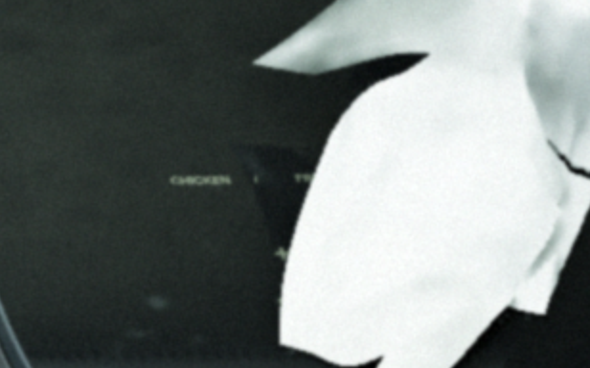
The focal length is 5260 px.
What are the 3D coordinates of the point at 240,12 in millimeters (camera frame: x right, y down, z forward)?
(-12, -37, 1141)

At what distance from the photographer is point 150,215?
1095mm

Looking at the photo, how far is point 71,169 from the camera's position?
1099mm

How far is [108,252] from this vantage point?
1086 mm

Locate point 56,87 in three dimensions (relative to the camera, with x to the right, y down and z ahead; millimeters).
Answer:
(-50, -20, 1113)

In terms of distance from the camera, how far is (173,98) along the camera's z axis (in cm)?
111.9

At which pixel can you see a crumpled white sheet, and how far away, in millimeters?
[472, 202], 1103 millimeters

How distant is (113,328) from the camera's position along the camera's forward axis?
1.072 metres

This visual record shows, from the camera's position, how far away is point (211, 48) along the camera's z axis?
1.132 m

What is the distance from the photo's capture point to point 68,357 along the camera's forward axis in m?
1.064

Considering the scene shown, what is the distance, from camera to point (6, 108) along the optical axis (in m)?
1.106
